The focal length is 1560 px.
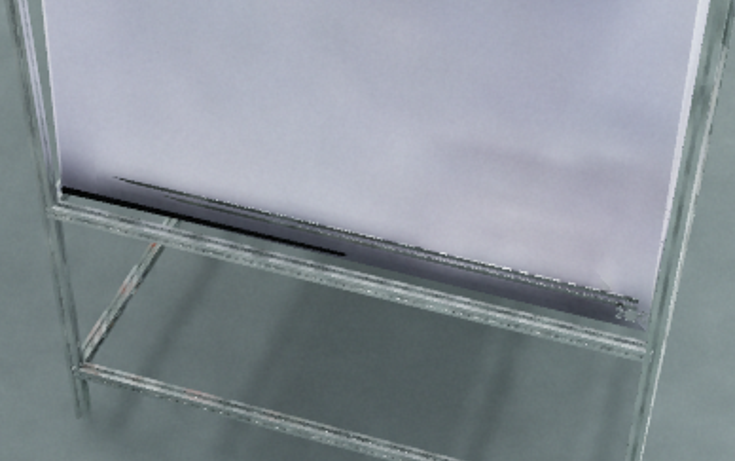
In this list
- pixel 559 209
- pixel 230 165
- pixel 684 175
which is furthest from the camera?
pixel 230 165

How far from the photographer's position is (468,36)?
105.36 inches

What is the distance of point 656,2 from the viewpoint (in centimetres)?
251.2

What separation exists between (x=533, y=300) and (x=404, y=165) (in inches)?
14.84

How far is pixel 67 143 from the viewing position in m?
3.159

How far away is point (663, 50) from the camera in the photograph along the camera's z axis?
8.412 feet

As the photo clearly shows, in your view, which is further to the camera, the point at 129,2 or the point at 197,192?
the point at 197,192

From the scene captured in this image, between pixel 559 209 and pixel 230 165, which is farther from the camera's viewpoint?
pixel 230 165

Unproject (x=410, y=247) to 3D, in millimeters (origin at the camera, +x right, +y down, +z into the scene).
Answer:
(83, 33, 3031)

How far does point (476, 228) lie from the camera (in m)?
2.948

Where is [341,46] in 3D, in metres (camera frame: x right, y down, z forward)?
(-0.046, -0.328, 2.779)

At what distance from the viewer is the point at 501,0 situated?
2608 millimetres

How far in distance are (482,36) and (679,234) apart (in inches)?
19.58

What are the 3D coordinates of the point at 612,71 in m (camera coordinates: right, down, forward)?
(0.417, -0.270, 2.623)

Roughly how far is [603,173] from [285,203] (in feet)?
2.162

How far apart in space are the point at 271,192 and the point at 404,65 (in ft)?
1.477

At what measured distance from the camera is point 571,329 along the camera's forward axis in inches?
118.41

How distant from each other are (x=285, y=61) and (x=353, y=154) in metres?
0.224

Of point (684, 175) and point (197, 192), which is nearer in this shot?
point (684, 175)

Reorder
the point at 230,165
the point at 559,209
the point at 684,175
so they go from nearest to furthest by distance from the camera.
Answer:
the point at 684,175
the point at 559,209
the point at 230,165

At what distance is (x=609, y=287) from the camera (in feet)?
9.621

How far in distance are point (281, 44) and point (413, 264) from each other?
1.738ft

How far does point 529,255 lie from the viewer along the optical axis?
2.947 m
